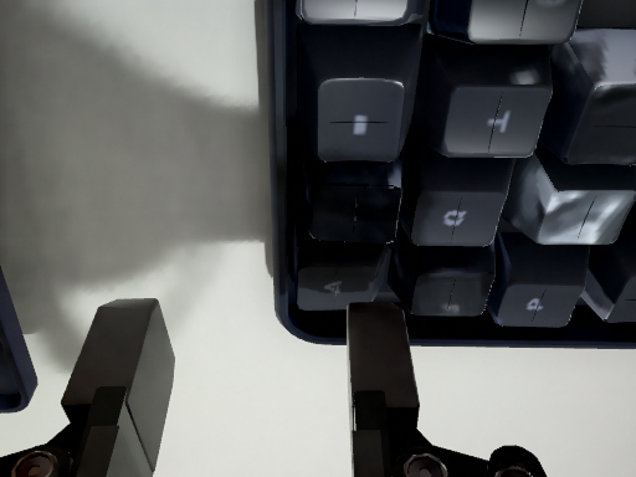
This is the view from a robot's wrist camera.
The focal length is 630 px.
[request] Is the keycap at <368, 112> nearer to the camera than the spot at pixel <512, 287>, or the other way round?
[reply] The closer one is the keycap at <368, 112>.
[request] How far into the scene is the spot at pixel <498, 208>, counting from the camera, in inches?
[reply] 4.0 in.
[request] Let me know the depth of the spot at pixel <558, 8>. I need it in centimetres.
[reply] Estimated at 7.9 cm.
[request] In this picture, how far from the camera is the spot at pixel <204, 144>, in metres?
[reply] Approximately 0.107 m.
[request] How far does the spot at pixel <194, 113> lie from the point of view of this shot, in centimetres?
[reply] It's roughly 10.3 cm from the lens.
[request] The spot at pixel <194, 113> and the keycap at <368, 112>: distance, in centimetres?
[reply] About 3.1 cm apart.
